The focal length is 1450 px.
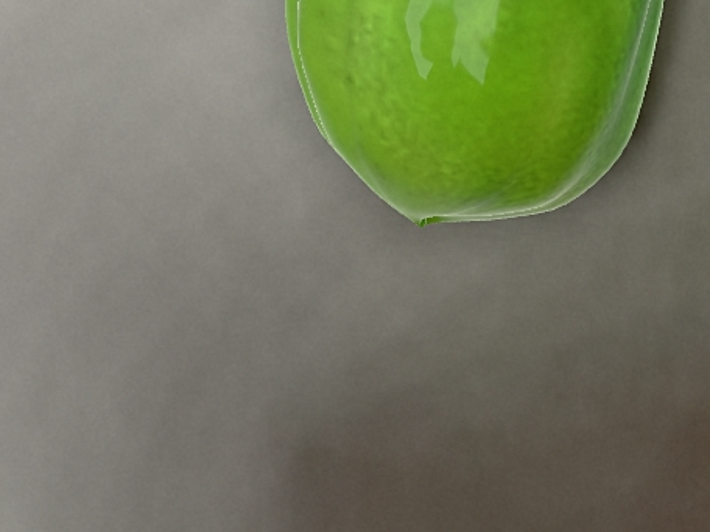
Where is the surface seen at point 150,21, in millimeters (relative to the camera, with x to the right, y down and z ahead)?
(-29, -34, 205)

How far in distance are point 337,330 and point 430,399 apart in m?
0.02

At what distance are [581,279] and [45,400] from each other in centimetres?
8.0

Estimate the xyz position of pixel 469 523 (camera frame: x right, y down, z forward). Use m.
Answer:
(0.016, 0.037, 0.206)

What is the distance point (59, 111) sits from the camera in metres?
0.21

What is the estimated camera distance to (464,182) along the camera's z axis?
0.534 feet

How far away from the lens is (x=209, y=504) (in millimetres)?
212

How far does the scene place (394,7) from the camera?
0.15 meters

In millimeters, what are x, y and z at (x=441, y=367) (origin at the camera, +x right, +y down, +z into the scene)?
(12, 14, 204)

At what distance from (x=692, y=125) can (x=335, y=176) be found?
1.95 inches

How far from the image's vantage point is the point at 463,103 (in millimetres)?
156

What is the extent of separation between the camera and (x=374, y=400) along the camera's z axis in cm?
20.6

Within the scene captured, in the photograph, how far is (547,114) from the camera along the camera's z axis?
0.520 feet

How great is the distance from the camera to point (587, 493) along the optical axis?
203mm

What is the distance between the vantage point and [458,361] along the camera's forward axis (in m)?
0.20

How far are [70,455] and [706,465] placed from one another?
0.09 metres

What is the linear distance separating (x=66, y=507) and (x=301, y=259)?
51 mm
